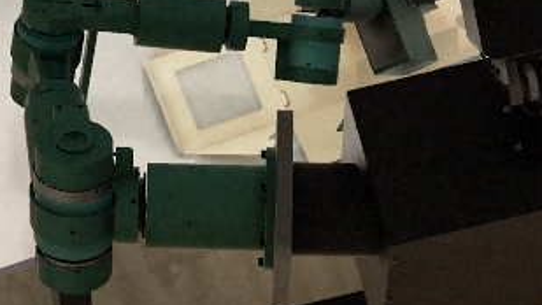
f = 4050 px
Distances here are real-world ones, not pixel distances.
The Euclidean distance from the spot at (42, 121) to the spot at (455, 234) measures 0.48 m.
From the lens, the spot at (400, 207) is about 3.75 m away.
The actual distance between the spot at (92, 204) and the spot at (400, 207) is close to 0.29 m.
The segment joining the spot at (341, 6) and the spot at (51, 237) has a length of 0.49 m.
